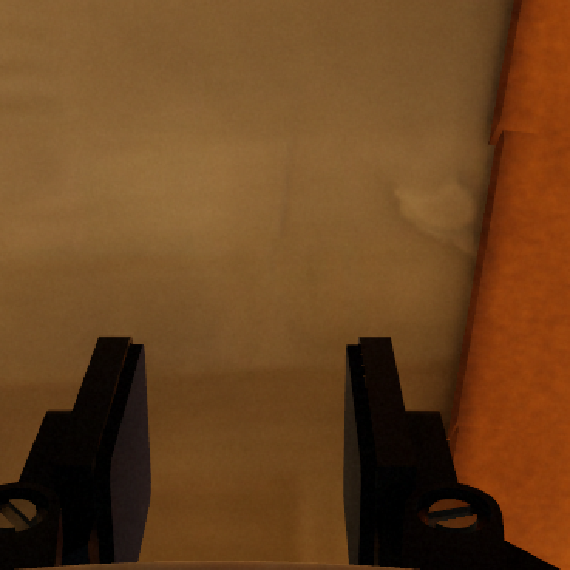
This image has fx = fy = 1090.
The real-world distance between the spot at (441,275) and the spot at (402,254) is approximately 0.4 in.
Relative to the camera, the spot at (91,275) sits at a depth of 9.7 in.
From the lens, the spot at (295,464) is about 10.4 in away.
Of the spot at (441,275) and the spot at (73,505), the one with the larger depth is the spot at (441,275).
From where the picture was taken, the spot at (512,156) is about 9.2 in away.
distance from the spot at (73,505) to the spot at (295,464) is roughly 4.9 in
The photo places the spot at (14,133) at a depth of 9.3 in.
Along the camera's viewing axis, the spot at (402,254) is 9.7 in out.
